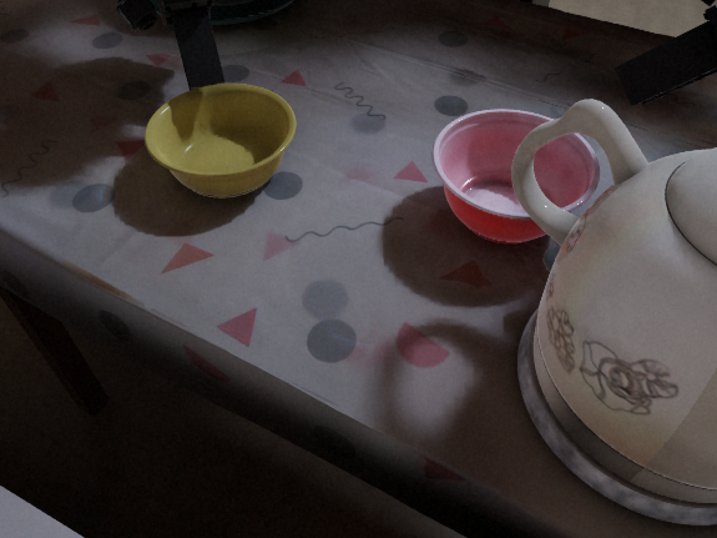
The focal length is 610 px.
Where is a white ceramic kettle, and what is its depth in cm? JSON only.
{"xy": [629, 328], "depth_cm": 26.6}
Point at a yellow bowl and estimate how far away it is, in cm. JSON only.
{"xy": [215, 136], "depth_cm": 53.3}
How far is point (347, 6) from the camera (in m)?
0.70
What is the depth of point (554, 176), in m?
0.48
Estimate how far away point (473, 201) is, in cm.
40.5
